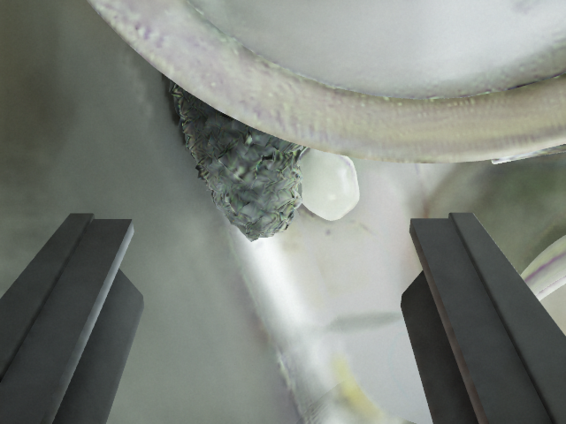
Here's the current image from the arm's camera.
the depth at the point at [428, 279], in centimeters?
10.1
From the camera's point of view, is the point at [293, 227] or the point at [73, 191] farther away?
point at [293, 227]
depth of the point at [164, 88]
Measure in centimeters.
20.1
Give me the range from the camera to the point at [295, 217]. Measure in centimeters.
22.5
Give the depth of the point at [62, 98] relative to the camera. Measure in centimeters.
16.8
What depth does the camera see the point at [191, 268] at, in centimeters?
21.3
